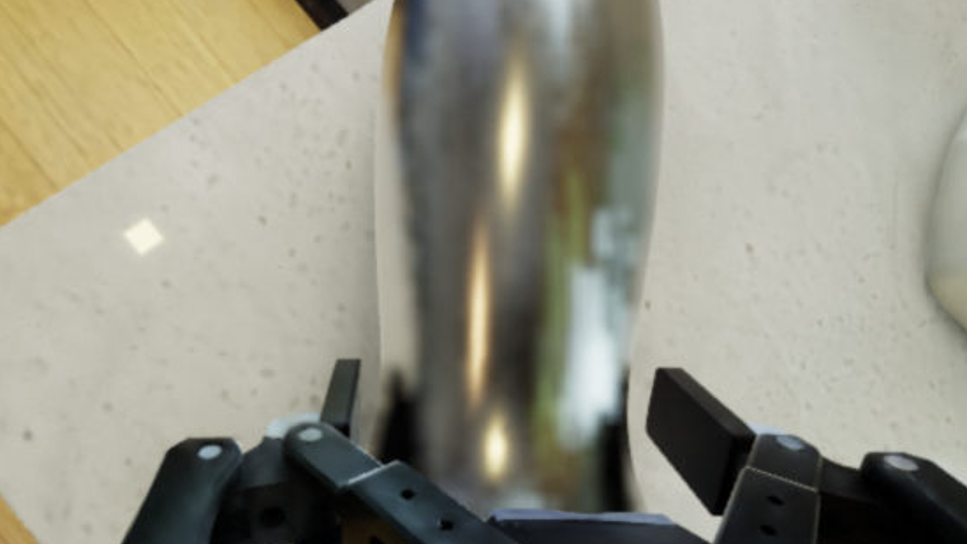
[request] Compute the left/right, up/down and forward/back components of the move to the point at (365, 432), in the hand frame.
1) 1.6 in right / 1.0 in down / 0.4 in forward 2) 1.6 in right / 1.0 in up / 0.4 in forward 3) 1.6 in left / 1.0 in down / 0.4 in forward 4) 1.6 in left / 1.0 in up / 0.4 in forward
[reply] 3)
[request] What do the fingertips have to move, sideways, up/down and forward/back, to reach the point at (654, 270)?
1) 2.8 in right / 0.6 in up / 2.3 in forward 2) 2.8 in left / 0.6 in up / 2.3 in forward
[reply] 1)
